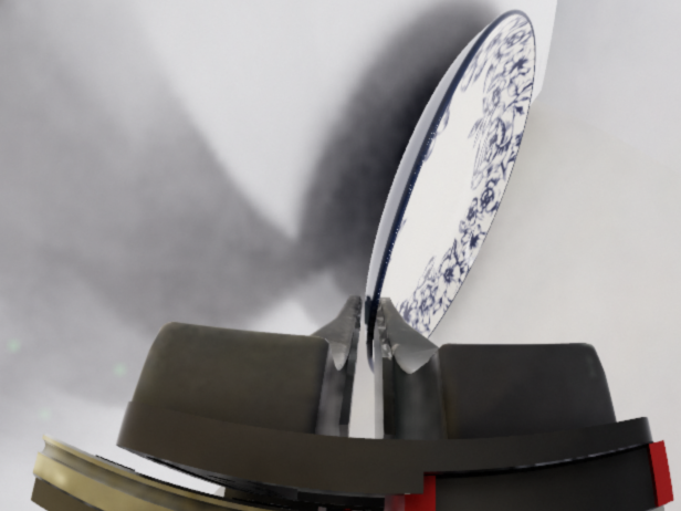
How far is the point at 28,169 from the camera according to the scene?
0.166 feet

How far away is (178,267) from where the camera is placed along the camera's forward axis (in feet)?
0.317

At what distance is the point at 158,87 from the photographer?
65 millimetres

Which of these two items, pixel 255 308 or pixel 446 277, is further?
pixel 446 277

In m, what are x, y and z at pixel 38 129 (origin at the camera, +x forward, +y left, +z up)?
(0.049, 0.058, 0.023)

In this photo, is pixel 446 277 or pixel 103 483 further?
pixel 446 277

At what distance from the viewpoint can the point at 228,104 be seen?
0.266 ft

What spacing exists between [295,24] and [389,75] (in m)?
0.051

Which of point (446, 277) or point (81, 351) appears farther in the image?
point (446, 277)

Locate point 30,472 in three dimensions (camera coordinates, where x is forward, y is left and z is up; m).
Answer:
(0.075, 0.109, -0.075)

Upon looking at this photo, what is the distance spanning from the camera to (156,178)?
0.077 m

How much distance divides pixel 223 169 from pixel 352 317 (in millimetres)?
60

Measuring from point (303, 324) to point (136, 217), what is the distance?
11.2 cm

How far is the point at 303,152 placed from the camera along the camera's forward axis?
11.2cm

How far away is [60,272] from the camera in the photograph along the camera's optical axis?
0.219 ft

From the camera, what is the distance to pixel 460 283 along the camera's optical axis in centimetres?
28.0

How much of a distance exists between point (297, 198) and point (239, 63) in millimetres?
54

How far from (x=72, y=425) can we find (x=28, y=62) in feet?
0.346

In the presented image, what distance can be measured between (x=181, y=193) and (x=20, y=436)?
0.306 feet

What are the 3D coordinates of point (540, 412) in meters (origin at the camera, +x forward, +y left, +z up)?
(0.030, -0.020, -0.016)

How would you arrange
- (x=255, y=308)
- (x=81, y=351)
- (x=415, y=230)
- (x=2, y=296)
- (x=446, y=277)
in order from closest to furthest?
(x=2, y=296) → (x=81, y=351) → (x=255, y=308) → (x=415, y=230) → (x=446, y=277)

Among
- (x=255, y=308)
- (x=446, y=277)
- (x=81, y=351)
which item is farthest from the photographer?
(x=446, y=277)

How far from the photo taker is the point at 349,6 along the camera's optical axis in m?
0.089
